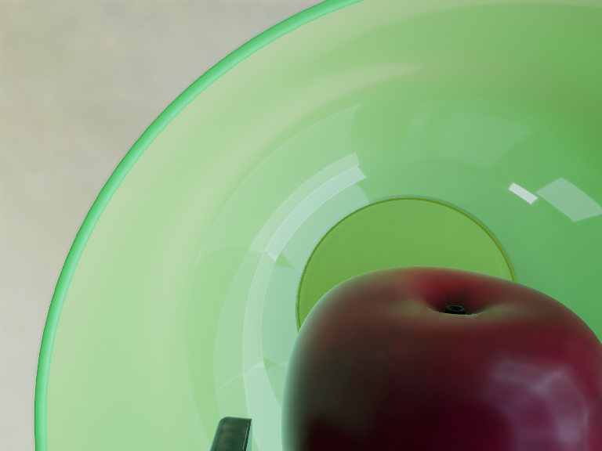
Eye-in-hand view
Prompt: From the wrist cam's point of view, where is the point at (21, 263) relative to the gripper's aim, horizontally and vertically (centimeters)? A rough figure will do.
Response: left: 11 cm, up: 4 cm

Prompt: Is the point at (179, 28) positioned to the left or right of the gripper in this frame?
Response: left

Prompt: Compute the displacement from the fingertips to the point at (255, 27) in the end-effector frame. I need it in centimeters. A rough figure will do.
Response: left: 4 cm, up: 10 cm, forward: 4 cm

